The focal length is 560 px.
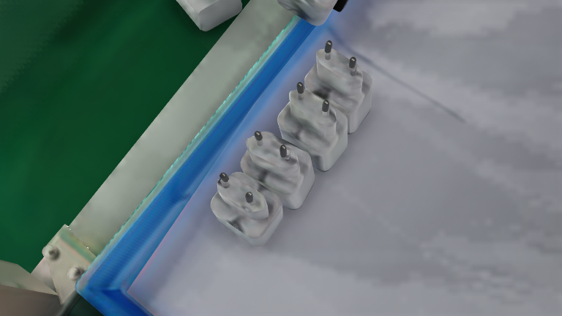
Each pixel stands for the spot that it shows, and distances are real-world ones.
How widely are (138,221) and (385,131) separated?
0.587 feet

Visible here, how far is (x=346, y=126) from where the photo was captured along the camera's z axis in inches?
13.82

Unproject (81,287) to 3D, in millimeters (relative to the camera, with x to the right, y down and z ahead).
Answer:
(-125, 81, 348)

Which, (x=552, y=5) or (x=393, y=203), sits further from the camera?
(x=552, y=5)

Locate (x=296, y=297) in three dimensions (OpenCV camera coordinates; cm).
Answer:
(1.0, 9.0, 35.9)

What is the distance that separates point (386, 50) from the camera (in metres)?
0.412

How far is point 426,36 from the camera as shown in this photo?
41.3 centimetres

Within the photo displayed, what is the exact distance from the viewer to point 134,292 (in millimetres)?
365

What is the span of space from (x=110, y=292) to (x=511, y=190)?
0.272 meters

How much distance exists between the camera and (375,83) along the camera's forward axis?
404mm

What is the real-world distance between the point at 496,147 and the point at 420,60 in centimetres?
8.3

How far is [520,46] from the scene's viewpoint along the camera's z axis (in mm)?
405

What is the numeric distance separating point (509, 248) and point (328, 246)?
0.117m

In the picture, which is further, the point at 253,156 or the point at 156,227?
the point at 156,227

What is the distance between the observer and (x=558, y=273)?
0.352m

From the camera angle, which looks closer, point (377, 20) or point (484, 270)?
point (484, 270)

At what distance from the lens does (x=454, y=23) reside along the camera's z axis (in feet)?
1.361
